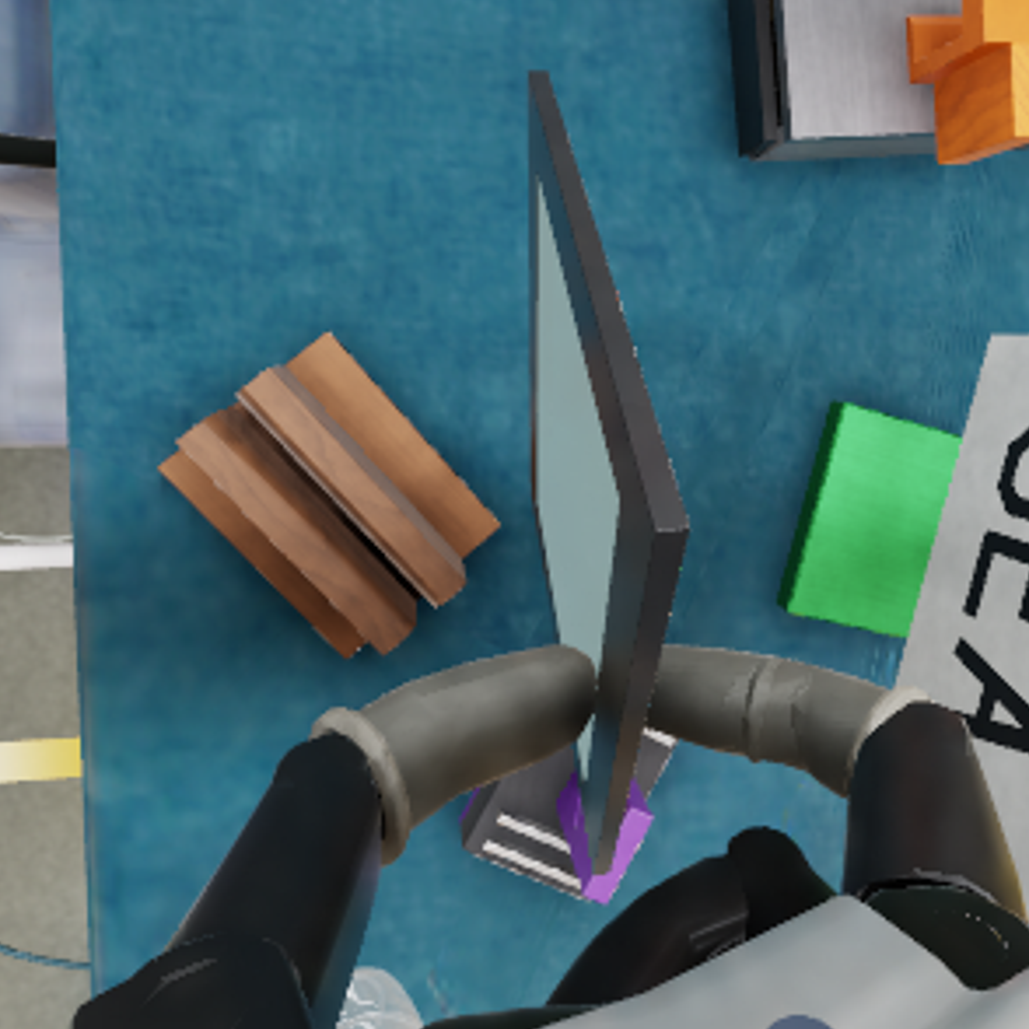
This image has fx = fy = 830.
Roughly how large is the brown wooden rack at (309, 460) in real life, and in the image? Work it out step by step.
Physical size: about 9.3 cm
Edges: (238, 392), (421, 597)
Size in the image = sqrt((421 - 238)^2 + (597 - 392)^2) = 275 px
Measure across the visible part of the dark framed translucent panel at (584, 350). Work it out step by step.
Physical size: about 11.5 cm
Edges: (539, 70), (644, 720)
Size in the image = sqrt((644 - 539)^2 + (720 - 70)^2) = 658 px
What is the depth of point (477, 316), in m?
0.295
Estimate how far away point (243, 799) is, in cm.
28.8
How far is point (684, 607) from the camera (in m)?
0.321
